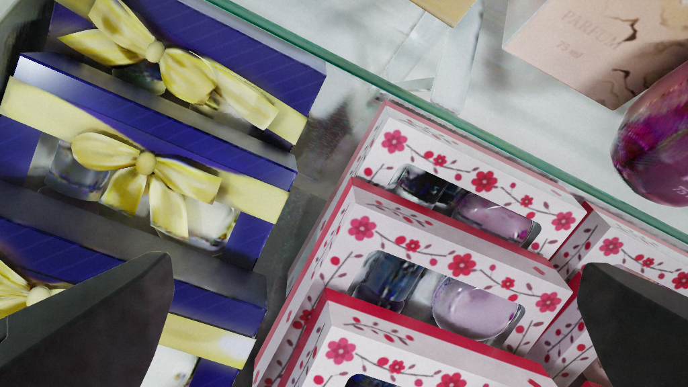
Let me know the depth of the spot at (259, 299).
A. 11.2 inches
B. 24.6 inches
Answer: A. 11.2 inches
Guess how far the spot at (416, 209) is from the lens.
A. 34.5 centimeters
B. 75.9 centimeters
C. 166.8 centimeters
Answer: A. 34.5 centimeters
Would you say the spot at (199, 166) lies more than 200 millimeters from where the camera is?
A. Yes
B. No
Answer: A. Yes
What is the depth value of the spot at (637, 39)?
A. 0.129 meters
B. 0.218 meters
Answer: B. 0.218 meters
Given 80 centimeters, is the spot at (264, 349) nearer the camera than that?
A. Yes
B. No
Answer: A. Yes
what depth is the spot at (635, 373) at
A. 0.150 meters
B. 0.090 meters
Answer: B. 0.090 meters
